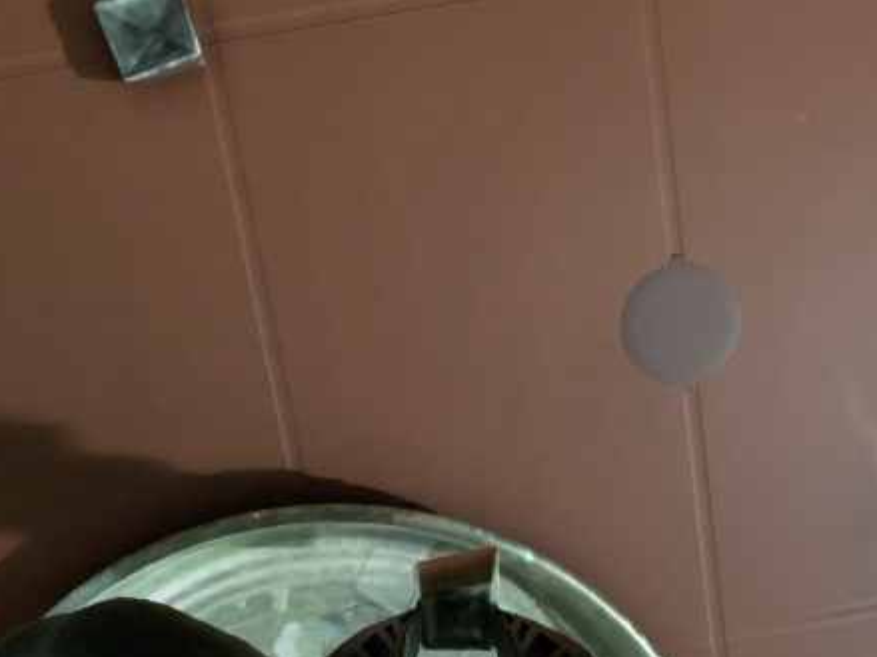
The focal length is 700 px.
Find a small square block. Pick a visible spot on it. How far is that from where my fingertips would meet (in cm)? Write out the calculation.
Where the fingertips would meet: pixel (457, 605), depth ≈ 20.5 cm
Small square block: pixel (442, 592), depth ≈ 19.7 cm
Forward = object depth − fingertip depth = 19.7 − 20.5 = -0.8 cm
Right of the fingertips ≈ -0.5 cm
Down from the fingertips ≈ -0.6 cm
Distance = √(forward² + right² + down²) = √((-0.8)² + (-0.5)² + (-0.6)²) = 1.1 cm
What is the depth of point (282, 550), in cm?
26.0
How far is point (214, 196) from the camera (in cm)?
24.1
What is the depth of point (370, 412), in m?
0.255
